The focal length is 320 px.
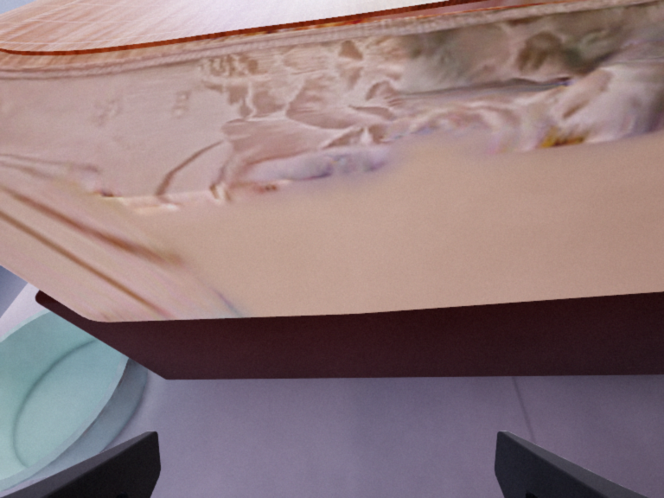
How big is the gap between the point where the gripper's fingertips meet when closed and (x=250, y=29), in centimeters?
24.1

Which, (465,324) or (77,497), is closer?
(77,497)

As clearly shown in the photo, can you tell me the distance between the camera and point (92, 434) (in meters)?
0.491

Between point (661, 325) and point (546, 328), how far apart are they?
123mm

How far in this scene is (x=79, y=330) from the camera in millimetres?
660

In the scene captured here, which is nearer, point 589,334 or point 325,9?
point 325,9

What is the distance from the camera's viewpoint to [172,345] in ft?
1.526

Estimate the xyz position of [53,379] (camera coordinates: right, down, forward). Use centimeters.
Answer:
(-56.0, 26.3, 63.4)

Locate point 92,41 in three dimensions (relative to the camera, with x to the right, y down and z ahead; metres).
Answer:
(-0.184, -0.159, 0.241)

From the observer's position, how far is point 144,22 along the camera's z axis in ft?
0.879

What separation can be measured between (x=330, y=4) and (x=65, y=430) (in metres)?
0.770

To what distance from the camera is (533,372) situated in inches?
19.45

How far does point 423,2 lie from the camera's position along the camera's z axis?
0.194 m

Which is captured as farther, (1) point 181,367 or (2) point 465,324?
(1) point 181,367

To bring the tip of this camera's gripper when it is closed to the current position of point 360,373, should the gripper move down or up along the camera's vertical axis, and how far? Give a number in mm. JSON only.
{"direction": "down", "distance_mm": 150}

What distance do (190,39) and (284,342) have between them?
358 mm

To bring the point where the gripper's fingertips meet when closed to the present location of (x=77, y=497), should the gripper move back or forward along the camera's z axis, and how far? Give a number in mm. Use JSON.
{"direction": "back", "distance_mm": 29}

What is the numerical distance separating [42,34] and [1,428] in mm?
684

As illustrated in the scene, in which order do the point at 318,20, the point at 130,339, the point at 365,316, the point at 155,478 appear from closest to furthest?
the point at 155,478
the point at 318,20
the point at 365,316
the point at 130,339

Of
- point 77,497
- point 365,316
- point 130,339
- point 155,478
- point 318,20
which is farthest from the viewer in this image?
point 130,339

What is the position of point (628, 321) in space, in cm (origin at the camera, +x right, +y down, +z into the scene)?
(33.9, 8.2, 36.0)

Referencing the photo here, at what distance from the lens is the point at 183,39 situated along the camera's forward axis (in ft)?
0.711

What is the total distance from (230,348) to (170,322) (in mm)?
98

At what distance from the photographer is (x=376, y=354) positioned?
46.1 cm

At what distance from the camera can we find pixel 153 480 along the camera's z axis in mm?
90

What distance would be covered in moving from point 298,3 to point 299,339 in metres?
0.365

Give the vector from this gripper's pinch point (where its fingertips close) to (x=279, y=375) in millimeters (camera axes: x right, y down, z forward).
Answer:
(-90, 162, 458)
